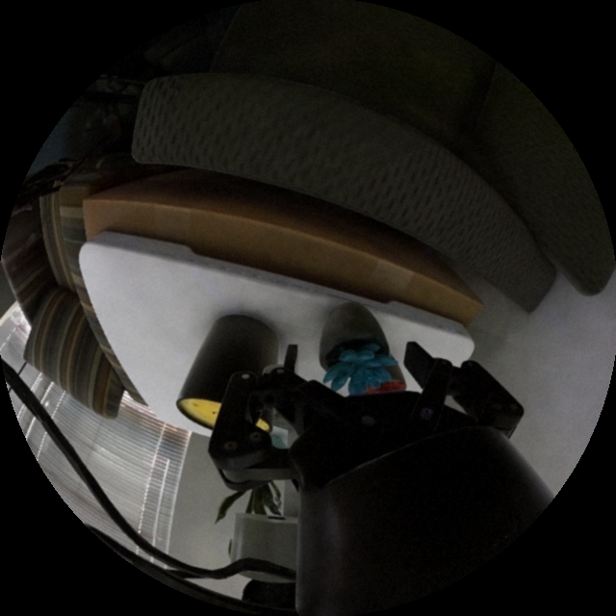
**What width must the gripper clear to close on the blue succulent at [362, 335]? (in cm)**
6

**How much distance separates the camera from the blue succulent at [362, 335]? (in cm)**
16

